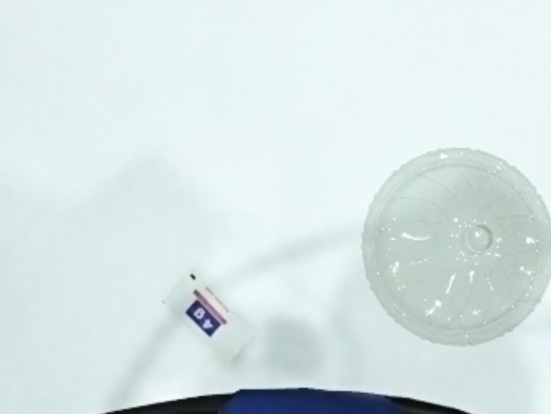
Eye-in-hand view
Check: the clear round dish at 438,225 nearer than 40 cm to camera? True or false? True.
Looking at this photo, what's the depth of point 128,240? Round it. Looks like 32 cm.
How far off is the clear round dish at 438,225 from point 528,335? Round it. Straight line: 10 cm.
